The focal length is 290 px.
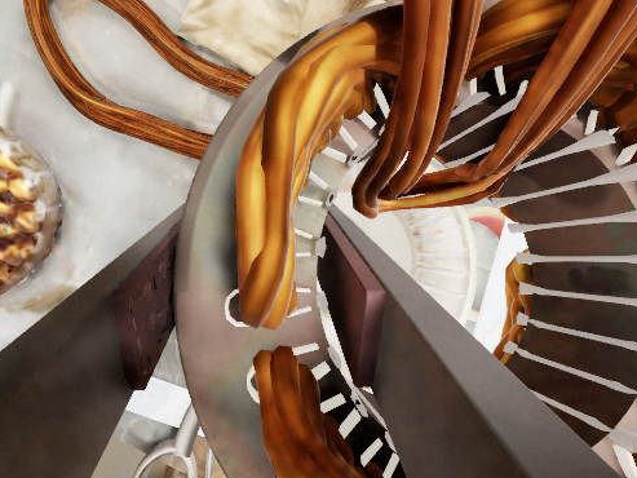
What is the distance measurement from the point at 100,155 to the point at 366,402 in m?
0.252

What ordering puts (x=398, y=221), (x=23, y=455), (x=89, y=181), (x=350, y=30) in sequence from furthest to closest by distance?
(x=89, y=181) > (x=398, y=221) > (x=350, y=30) > (x=23, y=455)

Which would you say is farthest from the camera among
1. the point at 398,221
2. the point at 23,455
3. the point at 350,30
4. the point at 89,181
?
the point at 89,181

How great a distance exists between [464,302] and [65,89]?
12.35 inches

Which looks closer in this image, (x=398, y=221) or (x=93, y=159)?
(x=398, y=221)

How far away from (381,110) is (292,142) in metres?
0.033

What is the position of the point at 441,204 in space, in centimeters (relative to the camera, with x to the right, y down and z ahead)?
(3.8, -1.2, 10.5)

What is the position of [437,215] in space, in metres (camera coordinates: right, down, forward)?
(0.060, -0.014, 0.170)

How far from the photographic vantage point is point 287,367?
5.2 centimetres

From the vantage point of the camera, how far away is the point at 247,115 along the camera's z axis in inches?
2.24

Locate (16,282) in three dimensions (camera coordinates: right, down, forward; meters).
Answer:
(-0.212, 0.030, 0.164)

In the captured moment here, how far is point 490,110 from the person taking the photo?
74 millimetres

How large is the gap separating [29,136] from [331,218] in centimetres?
26.9

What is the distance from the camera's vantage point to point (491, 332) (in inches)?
9.99

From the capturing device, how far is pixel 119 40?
209mm

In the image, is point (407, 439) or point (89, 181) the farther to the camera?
point (89, 181)

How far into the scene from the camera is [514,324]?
12.0 cm

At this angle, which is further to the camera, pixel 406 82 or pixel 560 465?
pixel 406 82

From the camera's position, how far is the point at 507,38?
60mm

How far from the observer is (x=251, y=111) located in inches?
2.25

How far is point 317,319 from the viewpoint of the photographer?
0.191ft

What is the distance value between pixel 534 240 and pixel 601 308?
0.024 meters

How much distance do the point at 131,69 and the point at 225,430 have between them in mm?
280
